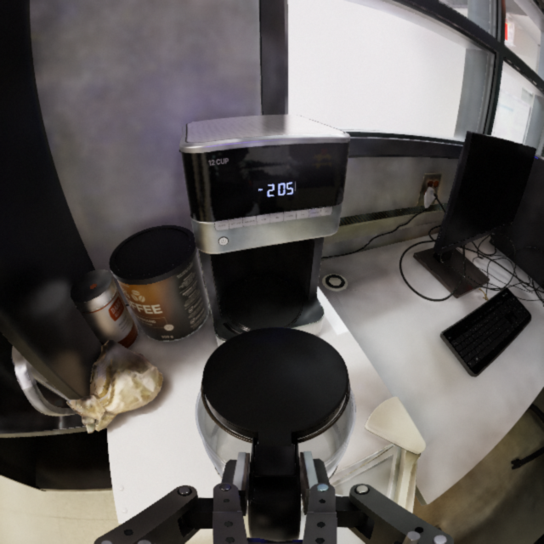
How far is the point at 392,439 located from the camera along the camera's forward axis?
331 mm

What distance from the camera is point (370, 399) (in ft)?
1.306

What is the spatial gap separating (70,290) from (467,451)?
86.7 cm

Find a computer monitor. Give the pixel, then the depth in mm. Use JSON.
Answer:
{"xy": [489, 178], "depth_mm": 541}

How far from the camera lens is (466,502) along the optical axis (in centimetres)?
68.4

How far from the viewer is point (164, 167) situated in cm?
48.1

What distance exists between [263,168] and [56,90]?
0.435 m

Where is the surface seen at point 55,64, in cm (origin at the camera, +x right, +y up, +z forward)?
(-38.1, 36.6, 26.7)

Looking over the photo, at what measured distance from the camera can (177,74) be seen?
37.7 cm

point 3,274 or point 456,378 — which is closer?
point 3,274

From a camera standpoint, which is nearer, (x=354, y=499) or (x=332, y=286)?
(x=354, y=499)

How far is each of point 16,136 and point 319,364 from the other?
0.502m

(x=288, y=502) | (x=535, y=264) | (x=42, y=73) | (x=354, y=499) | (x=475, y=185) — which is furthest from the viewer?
(x=535, y=264)

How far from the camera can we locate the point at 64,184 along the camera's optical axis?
41.1 centimetres

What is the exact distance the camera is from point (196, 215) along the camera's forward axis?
296 mm

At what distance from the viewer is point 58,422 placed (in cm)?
42.0

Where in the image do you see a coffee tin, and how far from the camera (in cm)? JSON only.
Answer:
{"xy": [172, 296], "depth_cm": 43.3}

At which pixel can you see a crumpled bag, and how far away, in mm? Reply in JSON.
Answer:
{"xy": [113, 393], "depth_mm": 343}

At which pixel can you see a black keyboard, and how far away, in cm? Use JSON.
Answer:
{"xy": [501, 327], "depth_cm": 61.9}

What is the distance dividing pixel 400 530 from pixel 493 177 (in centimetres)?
82.9

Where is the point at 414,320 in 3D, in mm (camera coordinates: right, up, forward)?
(403, -138, 690)
